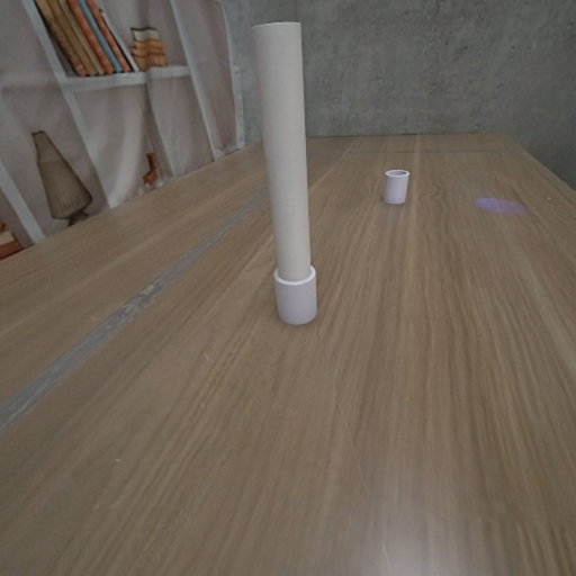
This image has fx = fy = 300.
Query: Estimate the camera's range to the pipe at (281, 87). I need it in inches. A rough figure will do. Format: JSON
Result: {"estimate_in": 6}
Query: Figure out whether the white connector at (394, 182) or the spot at (296, 246) is nearer the camera. Format: JSON
Result: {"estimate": "spot at (296, 246)"}
Query: Quick one: depth of the spot at (359, 233), in inches? A rough figure will do. Format: JSON
Result: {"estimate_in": 15}
Query: Are the camera and the spot at (559, 433) separated by more than 3 in? Format: JSON
Result: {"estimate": true}
Query: What's the camera depth reading for the spot at (438, 209), in inches? A rough figure will do. Format: JSON
Result: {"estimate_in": 17}
Query: What's the distance from my viewpoint to the spot at (187, 509), in inches? A rough figure will do. Format: JSON
Result: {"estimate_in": 6}
